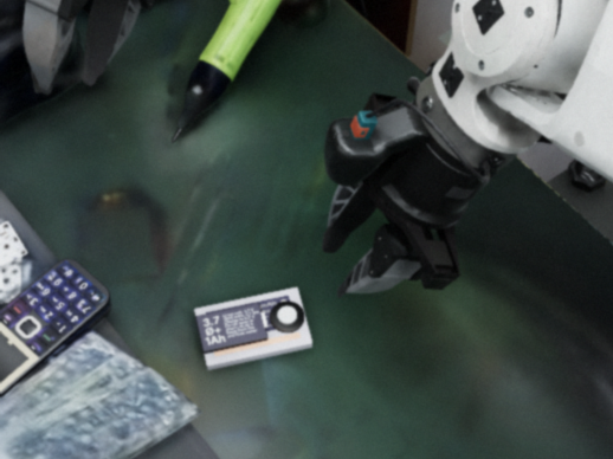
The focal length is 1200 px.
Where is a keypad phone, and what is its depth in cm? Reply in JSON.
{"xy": [45, 306], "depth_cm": 90.5}
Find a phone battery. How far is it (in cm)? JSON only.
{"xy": [245, 324], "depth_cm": 94.4}
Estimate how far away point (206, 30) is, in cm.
110.3
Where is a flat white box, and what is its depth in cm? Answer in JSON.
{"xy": [256, 353], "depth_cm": 93.9}
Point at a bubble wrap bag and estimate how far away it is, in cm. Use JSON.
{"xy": [76, 407], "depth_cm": 86.6}
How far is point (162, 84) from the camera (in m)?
1.070
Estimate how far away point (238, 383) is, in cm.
93.5
